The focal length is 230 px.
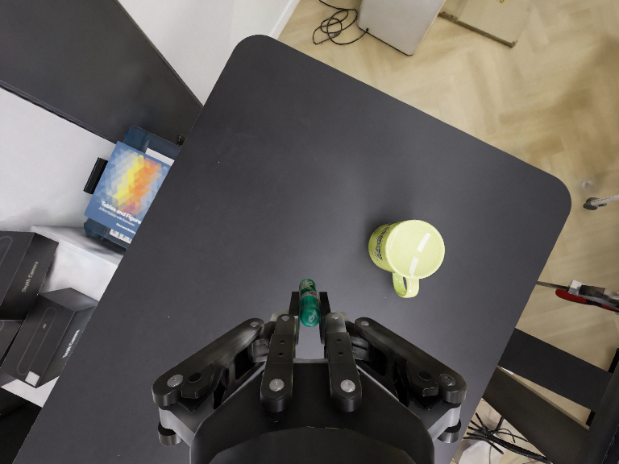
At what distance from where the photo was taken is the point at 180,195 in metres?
0.429

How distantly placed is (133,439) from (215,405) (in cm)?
50.6

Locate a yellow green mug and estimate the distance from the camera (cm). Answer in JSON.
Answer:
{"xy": [394, 242], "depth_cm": 32.9}

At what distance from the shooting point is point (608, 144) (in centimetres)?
117.8

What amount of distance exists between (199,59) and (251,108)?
2.180 feet

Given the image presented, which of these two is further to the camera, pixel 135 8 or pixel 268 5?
pixel 268 5

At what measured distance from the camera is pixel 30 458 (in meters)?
0.414

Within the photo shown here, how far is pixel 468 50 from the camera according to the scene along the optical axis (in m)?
1.200

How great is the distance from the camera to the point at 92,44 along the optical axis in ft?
1.832

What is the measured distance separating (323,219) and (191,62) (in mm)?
850

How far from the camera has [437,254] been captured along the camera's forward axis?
32.8 cm

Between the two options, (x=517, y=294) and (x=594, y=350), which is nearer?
(x=517, y=294)

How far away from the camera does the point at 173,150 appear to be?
70.6 centimetres

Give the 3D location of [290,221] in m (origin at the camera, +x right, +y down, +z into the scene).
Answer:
(-0.035, -0.020, 0.425)

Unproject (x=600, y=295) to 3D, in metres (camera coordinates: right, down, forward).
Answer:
(0.457, 0.099, 0.363)

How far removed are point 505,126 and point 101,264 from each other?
178.4cm

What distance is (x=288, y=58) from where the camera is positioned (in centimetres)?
43.6

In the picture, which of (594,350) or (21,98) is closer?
(21,98)
